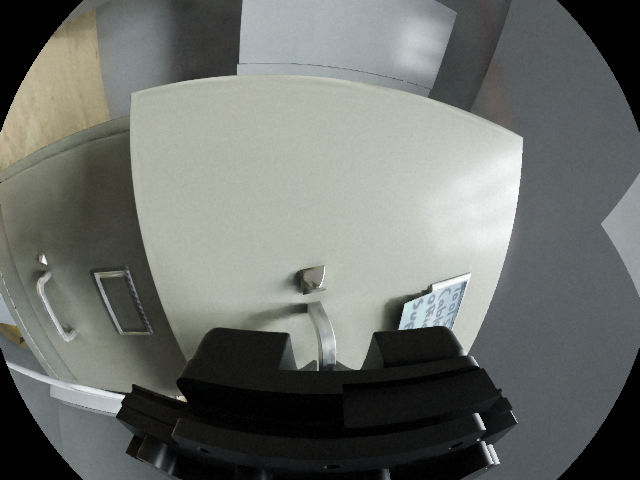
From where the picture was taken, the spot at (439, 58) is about 25.0in away.
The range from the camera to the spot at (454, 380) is 1.3in.
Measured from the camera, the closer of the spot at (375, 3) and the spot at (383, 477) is the spot at (383, 477).
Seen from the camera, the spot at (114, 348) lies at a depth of 7.7in.
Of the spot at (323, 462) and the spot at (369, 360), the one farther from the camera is the spot at (369, 360).
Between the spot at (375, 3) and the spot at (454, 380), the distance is 35.8in.
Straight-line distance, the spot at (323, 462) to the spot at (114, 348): 13.5in.
